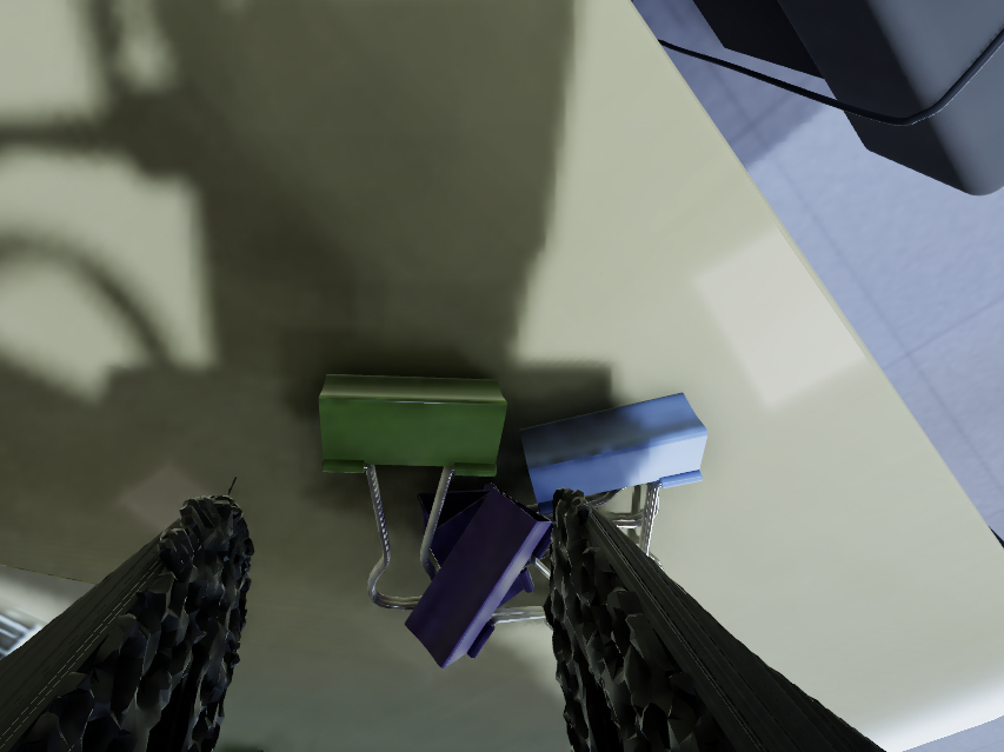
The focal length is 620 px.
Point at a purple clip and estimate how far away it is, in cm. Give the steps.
Pixel: (505, 525)
Endpoints: (456, 659), (548, 519)
Size in the image = sqrt((548 - 456)**2 + (659 - 519)**2) = 168 px
Real size ~ 3.3 cm
Depth = focal length * real size / size in the image = 620 * 3.3 / 168 = 12.2 cm
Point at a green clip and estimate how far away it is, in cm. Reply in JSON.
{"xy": [370, 428], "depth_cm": 10.9}
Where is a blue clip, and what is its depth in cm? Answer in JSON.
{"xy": [599, 461], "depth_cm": 11.4}
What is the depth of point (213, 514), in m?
0.08
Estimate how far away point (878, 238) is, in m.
0.89
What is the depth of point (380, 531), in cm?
11.9
